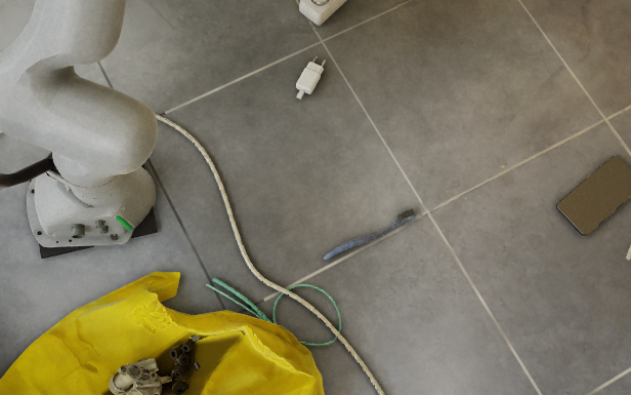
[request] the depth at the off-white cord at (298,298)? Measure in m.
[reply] It's roughly 1.32 meters from the lens.
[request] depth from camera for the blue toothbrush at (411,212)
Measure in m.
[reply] Estimated at 1.38 meters.
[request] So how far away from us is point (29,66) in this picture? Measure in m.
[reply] 0.99 meters.
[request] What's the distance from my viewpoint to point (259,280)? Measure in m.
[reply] Close to 1.34 meters.
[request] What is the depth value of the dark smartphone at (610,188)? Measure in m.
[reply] Approximately 1.41 meters.
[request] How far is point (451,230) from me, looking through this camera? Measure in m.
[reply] Maybe 1.38 meters.
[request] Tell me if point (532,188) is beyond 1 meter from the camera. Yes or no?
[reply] Yes
